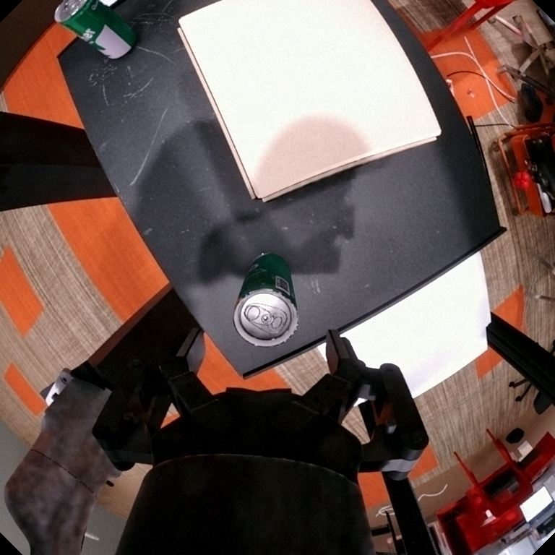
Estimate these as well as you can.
(1) What distance is the box located at <339, 109> from the camera at in inches? Leave out the unit.
Solution: 7.2
(2) What distance is the green can located at <267, 280> from the camera at in inches? Leave out the unit.
Solution: 8.4
(3) What distance is the spot at <102, 85> from the camera at in inches? Leave out the unit.
Solution: 9.4
(4) What distance is the spot at <373, 334> from the camera at in inches? Leave out the unit.
Solution: 14.2
(5) What distance is the spot at <231, 326> from the camera at in inches? Leave out the unit.
Solution: 13.8
